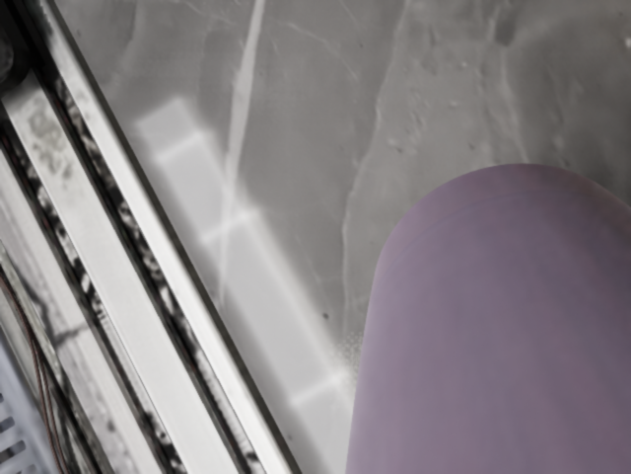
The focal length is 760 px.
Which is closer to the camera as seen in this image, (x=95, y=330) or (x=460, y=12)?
(x=460, y=12)

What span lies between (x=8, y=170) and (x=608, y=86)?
0.231 meters

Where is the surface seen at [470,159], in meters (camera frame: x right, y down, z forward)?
(0.052, -0.026, 0.254)

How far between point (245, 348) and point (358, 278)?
0.166 ft

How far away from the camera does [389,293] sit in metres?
0.136

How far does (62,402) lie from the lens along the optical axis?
311 millimetres

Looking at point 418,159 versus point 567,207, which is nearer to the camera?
point 567,207

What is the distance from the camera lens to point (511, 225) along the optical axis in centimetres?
12.6

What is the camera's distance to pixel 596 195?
14.1 cm

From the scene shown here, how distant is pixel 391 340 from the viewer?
4.71 inches

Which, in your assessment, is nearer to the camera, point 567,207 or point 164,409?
point 567,207

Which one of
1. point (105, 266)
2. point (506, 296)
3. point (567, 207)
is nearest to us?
point (506, 296)

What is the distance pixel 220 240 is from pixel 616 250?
188mm

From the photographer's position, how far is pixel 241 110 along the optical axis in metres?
0.279

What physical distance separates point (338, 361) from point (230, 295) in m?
0.047

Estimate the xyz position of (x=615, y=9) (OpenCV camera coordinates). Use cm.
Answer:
(9.4, -7.1, 23.8)

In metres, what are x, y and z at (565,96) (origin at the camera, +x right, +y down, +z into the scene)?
(0.080, -0.045, 0.244)

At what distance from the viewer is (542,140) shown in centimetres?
24.7

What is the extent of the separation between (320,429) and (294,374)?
2.2cm

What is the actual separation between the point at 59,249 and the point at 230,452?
10.9 centimetres

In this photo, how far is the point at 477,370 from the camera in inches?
3.68

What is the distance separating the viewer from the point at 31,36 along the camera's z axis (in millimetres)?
312

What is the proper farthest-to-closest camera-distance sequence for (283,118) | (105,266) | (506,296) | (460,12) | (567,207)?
(105,266) → (283,118) → (460,12) → (567,207) → (506,296)
